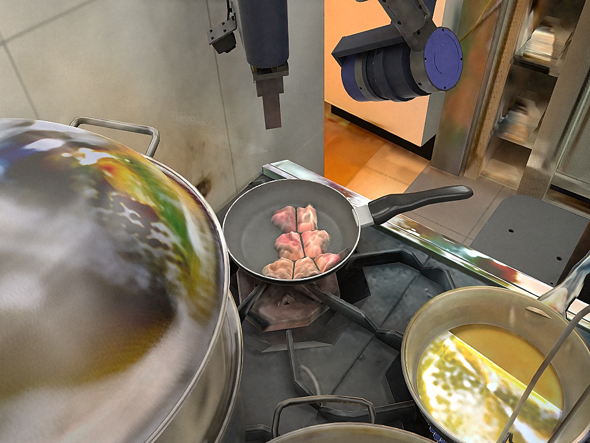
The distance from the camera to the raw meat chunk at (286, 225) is 29.6 in.
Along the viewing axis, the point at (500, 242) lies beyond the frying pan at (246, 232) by 22.9 in.
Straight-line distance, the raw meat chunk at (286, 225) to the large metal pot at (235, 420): 12.7 in.
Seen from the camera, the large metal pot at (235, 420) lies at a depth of 18.9 in.
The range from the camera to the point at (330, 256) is 27.7 in.
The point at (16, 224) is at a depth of 11.7 in.
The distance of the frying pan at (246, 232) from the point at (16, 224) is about 18.3 in.
